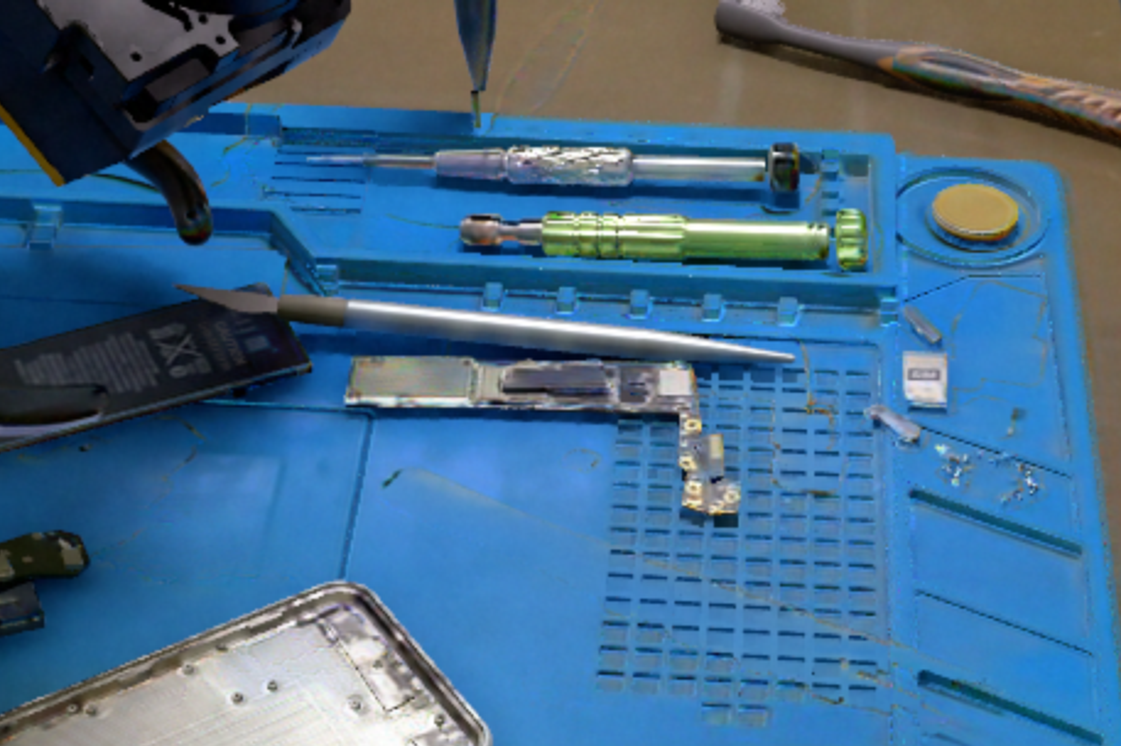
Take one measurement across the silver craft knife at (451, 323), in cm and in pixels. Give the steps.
Physical size ≈ 15.1 cm
Opposite edges: (201, 298), (794, 359)
Size in pixels = √((794 - 201)² + (359 - 298)²) = 596 px
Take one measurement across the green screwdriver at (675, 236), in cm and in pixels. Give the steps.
Physical size ≈ 9.7 cm
Opposite edges: (459, 230), (828, 241)
Size in pixels = √((828 - 459)² + (241 - 230)²) = 369 px
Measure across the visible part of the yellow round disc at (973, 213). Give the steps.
Physical size ≈ 2.3 cm
Opposite edges: (932, 213), (1017, 213)
Size in pixels = 1017 - 932 = 85 px
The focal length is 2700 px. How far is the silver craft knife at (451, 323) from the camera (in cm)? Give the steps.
Depth = focal length × physical size / size in pixels = 2700 × 15.1 / 596 = 68.4 cm
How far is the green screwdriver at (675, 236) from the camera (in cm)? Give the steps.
Depth = focal length × physical size / size in pixels = 2700 × 9.7 / 369 = 71.0 cm
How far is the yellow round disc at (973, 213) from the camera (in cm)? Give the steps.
Depth = focal length × physical size / size in pixels = 2700 × 2.3 / 85 = 73.1 cm
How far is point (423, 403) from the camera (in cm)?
66.4
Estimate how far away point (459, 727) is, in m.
0.580
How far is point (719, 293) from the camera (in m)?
0.698
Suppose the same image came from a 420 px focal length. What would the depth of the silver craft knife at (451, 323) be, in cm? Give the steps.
Depth = focal length × physical size / size in pixels = 420 × 15.1 / 596 = 10.6 cm
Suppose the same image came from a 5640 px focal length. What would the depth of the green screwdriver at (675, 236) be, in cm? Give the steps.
Depth = focal length × physical size / size in pixels = 5640 × 9.7 / 369 = 148.3 cm
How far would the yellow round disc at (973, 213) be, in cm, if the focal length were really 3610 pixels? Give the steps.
Depth = focal length × physical size / size in pixels = 3610 × 2.3 / 85 = 97.7 cm
